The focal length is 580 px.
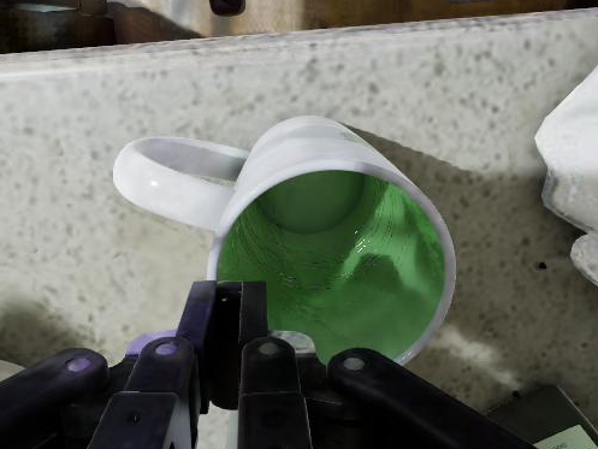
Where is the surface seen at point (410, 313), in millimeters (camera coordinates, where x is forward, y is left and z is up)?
(224, -42, -34)

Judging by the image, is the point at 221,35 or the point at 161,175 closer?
the point at 161,175

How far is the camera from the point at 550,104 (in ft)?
1.099

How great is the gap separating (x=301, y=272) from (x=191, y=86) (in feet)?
0.395

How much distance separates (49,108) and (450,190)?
235mm

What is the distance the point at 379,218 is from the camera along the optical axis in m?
0.298

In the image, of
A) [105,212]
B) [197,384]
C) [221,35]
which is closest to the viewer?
[197,384]

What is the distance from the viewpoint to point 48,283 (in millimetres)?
354

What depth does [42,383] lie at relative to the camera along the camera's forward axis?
116 mm

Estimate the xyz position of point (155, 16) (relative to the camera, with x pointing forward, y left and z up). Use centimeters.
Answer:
(110.6, 27.5, 40.0)

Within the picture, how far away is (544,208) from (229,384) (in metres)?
0.253

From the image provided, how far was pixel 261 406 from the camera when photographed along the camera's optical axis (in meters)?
0.104

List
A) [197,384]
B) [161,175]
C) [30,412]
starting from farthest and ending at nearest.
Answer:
[161,175] → [197,384] → [30,412]

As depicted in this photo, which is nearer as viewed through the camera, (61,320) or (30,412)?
(30,412)

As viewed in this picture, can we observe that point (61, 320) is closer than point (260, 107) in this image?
No

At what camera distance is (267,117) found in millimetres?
329

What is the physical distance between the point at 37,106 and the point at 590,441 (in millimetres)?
364

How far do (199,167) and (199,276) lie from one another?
0.103 m

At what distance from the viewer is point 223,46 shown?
319 mm

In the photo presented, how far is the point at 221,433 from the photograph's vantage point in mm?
395

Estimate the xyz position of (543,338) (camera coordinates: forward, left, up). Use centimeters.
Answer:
(38.3, -15.6, -7.3)

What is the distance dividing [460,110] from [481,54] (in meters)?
0.031

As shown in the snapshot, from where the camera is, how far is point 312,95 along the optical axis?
0.326m
